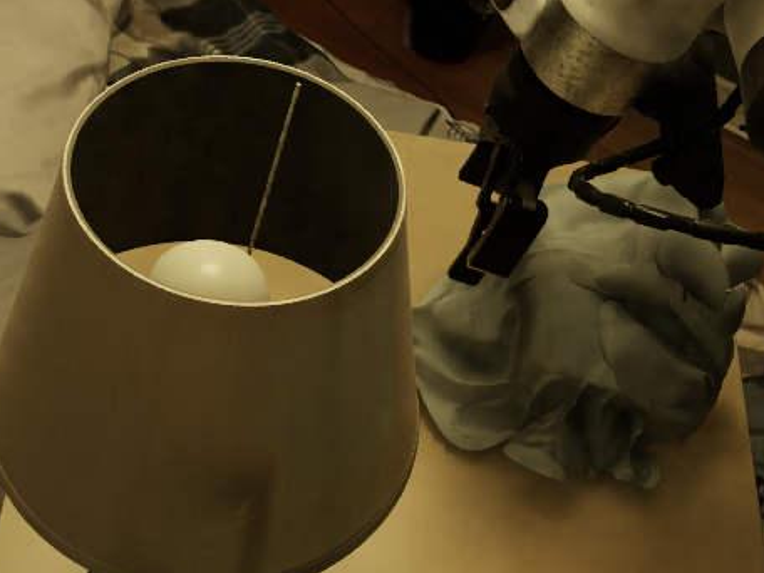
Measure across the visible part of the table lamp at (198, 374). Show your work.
Physical size ≈ 20.6 cm
Opposite edges: (10, 310), (416, 448)
Apparent size = √((416 − 10)² + (448 − 310)²) = 429 px
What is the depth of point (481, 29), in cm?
281.2
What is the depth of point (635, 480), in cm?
97.9
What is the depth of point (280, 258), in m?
1.071
